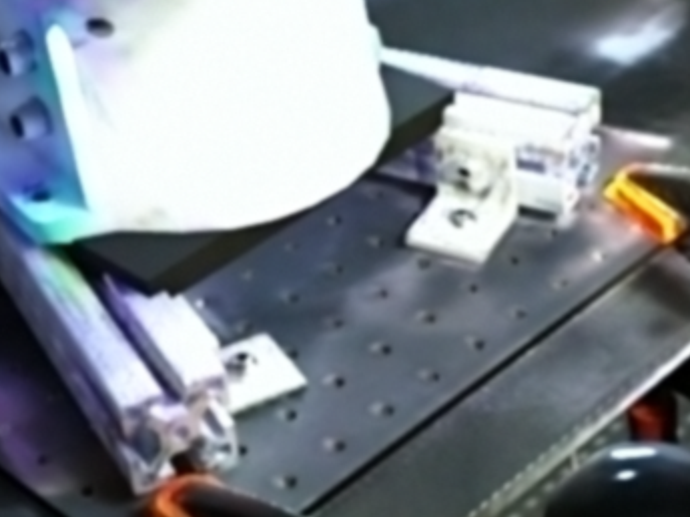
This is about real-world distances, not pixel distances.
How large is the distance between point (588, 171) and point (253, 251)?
14.6cm

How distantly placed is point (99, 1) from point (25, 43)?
4.5 centimetres

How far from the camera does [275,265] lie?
0.752 metres

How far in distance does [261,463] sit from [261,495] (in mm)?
17

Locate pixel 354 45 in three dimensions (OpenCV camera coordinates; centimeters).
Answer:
(0.4, -8.3, 70.3)

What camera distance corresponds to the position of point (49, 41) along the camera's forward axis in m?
0.649

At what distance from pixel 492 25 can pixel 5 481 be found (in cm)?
38.2

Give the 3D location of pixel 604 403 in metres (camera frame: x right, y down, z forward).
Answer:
(0.096, 0.054, 0.679)

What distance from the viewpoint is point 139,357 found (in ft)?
2.148

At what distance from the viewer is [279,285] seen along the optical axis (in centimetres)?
74.0

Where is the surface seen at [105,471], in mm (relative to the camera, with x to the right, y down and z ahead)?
(-87, 77, 655)

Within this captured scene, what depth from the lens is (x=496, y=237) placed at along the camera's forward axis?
2.450ft

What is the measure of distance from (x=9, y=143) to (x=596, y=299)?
0.803ft

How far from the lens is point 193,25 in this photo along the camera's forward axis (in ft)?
2.129

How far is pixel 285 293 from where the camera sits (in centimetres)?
73.6

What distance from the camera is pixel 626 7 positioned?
0.926 meters

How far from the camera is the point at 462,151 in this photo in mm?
753
